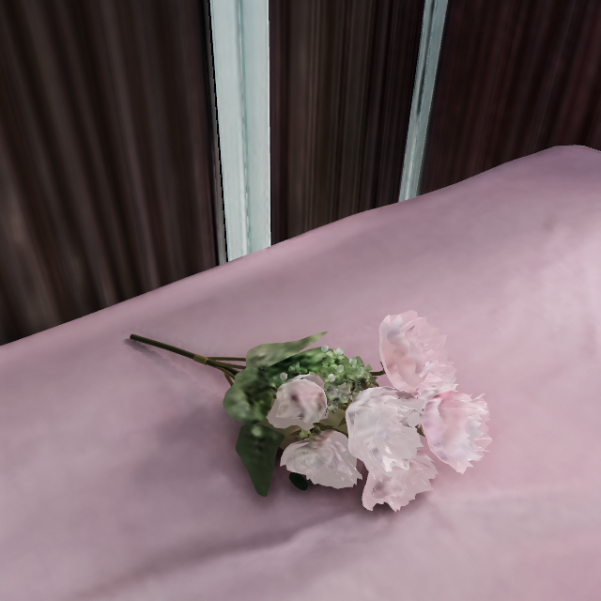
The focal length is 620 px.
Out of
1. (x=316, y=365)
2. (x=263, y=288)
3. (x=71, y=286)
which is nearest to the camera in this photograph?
(x=316, y=365)

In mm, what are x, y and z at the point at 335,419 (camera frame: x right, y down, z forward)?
(25, 84, 442)

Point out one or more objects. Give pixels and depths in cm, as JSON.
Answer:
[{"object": "pink artificial flower bouquet", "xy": [311, 423], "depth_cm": 39.0}]

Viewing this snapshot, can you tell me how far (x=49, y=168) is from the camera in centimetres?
54.0

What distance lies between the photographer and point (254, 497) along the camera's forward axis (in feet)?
1.315

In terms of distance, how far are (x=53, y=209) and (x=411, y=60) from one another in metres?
0.528

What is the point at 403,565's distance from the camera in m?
0.366

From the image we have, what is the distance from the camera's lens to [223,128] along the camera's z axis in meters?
0.609

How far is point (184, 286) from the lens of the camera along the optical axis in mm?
572

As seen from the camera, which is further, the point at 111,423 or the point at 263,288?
the point at 263,288

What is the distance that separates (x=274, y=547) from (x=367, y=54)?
1.921ft

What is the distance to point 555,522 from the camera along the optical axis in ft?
1.277

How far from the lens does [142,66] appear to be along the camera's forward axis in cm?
54.7

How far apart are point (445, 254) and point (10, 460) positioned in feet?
1.394

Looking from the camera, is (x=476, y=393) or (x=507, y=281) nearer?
(x=476, y=393)

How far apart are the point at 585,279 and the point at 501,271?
0.077 metres

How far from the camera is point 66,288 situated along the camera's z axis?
2.000ft

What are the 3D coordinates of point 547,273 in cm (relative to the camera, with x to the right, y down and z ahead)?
(23.6, -2.6, 59.7)
